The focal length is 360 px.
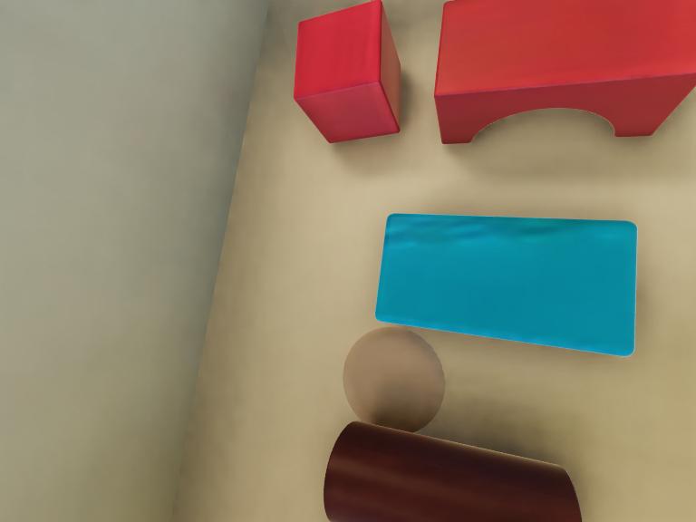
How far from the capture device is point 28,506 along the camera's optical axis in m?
0.092

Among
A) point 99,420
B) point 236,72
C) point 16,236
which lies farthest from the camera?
point 236,72

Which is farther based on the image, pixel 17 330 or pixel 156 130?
pixel 156 130

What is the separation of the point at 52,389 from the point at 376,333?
0.303 ft

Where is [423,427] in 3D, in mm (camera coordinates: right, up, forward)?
(24, -52, 112)

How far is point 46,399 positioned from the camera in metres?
0.094

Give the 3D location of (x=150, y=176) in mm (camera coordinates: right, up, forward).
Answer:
(-64, 28, 117)

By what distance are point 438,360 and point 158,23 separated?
140 mm

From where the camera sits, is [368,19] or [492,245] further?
[368,19]

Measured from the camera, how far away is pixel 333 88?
110 millimetres

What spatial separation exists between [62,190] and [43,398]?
54mm

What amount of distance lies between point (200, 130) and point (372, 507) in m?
0.134

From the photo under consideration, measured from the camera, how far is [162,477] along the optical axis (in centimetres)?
13.2

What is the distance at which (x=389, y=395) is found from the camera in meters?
0.118

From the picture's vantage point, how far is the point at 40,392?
93 millimetres

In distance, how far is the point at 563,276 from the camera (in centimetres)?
8.1

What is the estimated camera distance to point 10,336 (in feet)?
0.281
